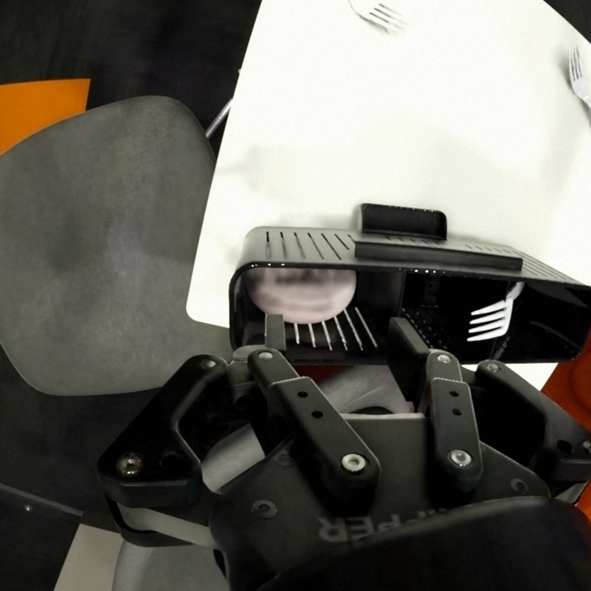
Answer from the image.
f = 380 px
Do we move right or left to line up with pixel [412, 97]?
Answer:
right
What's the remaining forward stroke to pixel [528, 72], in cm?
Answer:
15.0 cm
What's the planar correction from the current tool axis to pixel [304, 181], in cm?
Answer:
0.2 cm left, 6.1 cm up
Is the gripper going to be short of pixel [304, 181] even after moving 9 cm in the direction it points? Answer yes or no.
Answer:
yes
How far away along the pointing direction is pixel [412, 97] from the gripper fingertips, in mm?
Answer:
148 mm
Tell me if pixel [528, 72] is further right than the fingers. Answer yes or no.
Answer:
yes
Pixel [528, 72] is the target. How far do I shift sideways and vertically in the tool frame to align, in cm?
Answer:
20.4 cm right, 19.0 cm up
